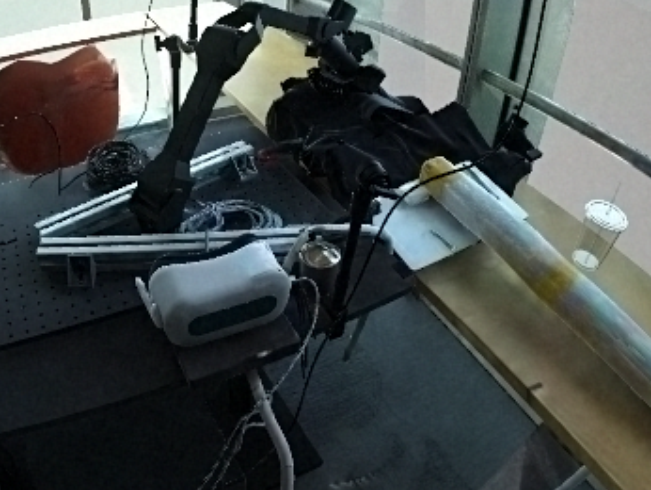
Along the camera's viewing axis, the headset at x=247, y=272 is 598 mm out.
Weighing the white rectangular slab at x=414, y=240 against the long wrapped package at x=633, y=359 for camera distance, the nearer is the long wrapped package.
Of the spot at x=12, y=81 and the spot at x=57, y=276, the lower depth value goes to the spot at x=57, y=276.
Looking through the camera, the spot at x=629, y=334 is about 647 mm away.
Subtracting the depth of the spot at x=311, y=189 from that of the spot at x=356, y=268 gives -160 mm.
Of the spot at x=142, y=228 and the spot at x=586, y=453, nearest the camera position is the spot at x=586, y=453.
